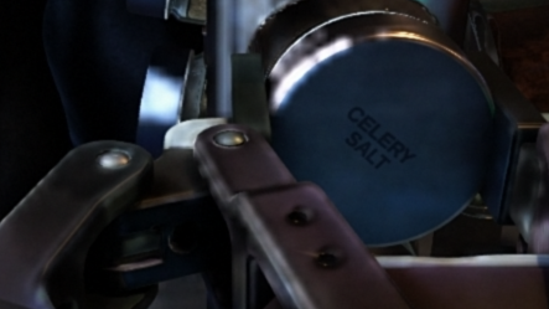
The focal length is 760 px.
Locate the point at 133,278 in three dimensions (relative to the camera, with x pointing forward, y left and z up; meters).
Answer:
(0.122, 0.023, -0.020)

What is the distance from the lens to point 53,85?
1.179 ft

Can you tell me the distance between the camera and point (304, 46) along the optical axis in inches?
5.68

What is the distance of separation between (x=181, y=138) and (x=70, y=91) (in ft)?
0.755

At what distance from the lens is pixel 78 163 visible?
4.55 inches

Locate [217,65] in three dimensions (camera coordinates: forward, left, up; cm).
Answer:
(19.0, 1.4, 2.3)

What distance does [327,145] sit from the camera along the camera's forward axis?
0.473ft

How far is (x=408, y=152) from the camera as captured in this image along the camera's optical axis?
0.146 m

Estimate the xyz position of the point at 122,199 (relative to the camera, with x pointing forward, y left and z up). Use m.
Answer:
(0.111, 0.022, -0.006)

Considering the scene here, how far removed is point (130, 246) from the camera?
0.393 feet

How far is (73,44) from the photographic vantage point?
0.340 meters

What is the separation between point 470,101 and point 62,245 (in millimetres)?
80

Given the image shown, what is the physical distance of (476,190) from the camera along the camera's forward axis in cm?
15.1

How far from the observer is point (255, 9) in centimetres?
17.0

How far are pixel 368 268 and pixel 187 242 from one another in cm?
4.4
